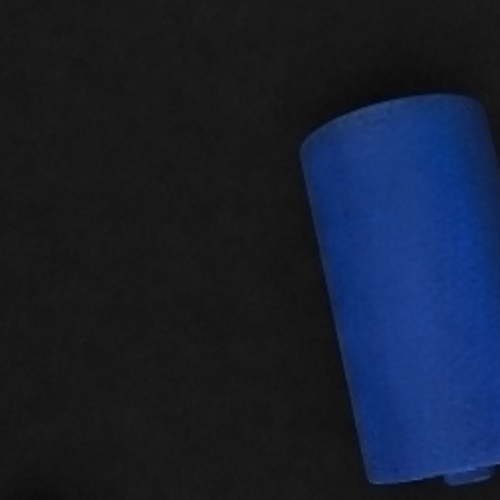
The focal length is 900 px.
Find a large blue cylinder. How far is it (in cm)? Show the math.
Position in the image: (405, 276)
Edge pixels: (378, 103), (472, 481)
Apparent span = √((472 - 378)² + (481 - 103)²) = 390 px
Real span ≈ 6.1 cm
Depth = focal length · real span / apparent span = 900 · 6.1 / 390 = 14.1 cm
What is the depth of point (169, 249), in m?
0.172
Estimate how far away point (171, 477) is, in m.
0.165
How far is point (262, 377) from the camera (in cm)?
16.7
